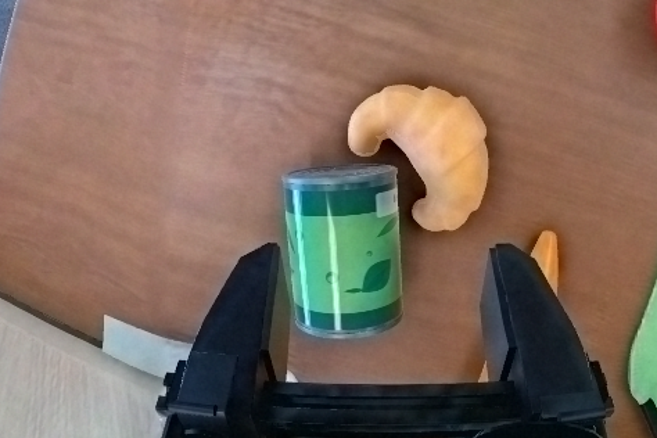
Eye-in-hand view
The curved toy food — depth? 20.2 cm
gripper pushed 2.7 cm where it points... still short of the white strip? yep
Is the curved toy food left or right of the gripper, and by how much? 2.5 cm right
Gripper aimed at the spot at (x=415, y=277), within 3.4 cm? nope
Left of the end effector or right of it, where's the white strip? left
How deep is the green can relative to the fingertips, in the gripper's pointing direction? 4.5 cm
